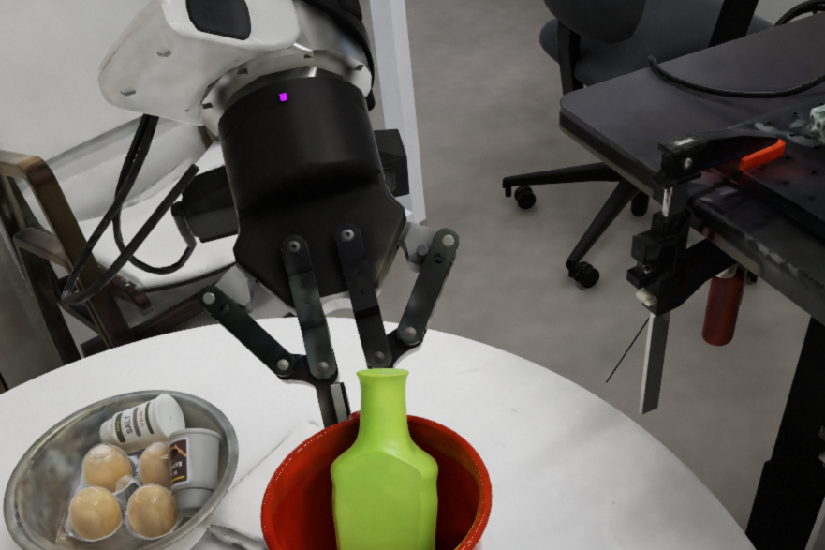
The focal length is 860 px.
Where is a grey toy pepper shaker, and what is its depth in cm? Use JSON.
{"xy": [186, 477], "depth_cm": 70.6}
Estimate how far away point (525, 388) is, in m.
0.83
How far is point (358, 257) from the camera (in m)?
0.40
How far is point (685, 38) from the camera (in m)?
1.87
